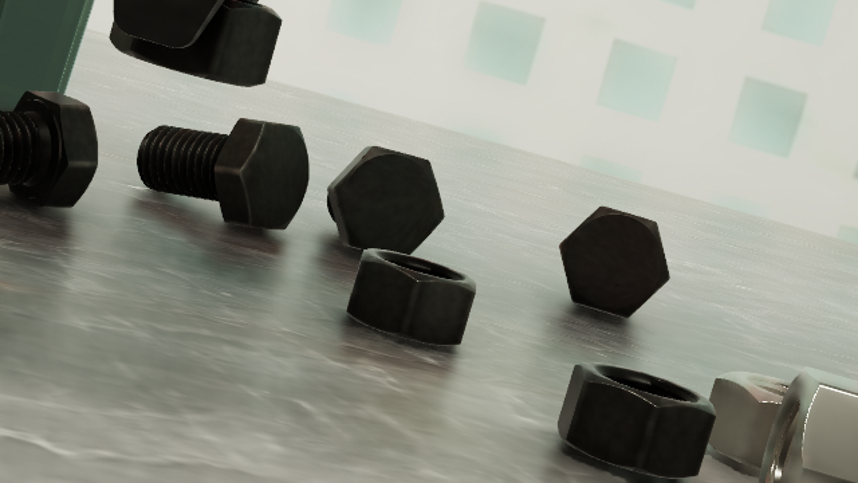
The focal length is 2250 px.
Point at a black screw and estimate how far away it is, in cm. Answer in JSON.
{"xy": [272, 167], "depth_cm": 46.3}
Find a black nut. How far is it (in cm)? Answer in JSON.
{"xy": [658, 416], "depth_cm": 32.8}
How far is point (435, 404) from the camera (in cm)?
34.4
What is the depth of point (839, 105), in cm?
96.6
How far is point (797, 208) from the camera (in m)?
0.970
